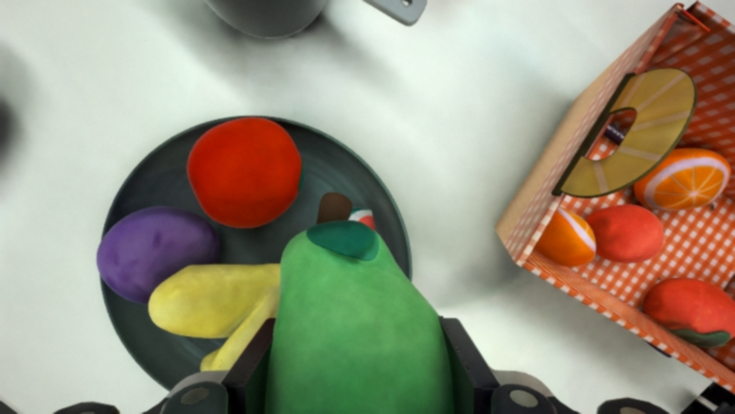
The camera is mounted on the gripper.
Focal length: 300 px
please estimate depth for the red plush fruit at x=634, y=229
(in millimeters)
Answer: It's roughly 228 millimeters from the lens.
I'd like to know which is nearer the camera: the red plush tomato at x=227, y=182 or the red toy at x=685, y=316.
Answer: Going with the red plush tomato.
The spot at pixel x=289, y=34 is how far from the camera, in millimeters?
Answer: The camera is 250 millimeters from the spot at pixel x=289, y=34.
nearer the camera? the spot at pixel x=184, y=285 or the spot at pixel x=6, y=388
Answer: the spot at pixel x=184, y=285
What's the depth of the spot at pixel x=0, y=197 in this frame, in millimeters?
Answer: Roughly 265 millimeters.
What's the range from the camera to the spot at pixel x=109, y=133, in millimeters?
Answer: The camera is 263 millimeters from the spot at pixel x=109, y=133.
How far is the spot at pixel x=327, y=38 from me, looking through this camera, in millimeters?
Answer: Maybe 259 millimeters.
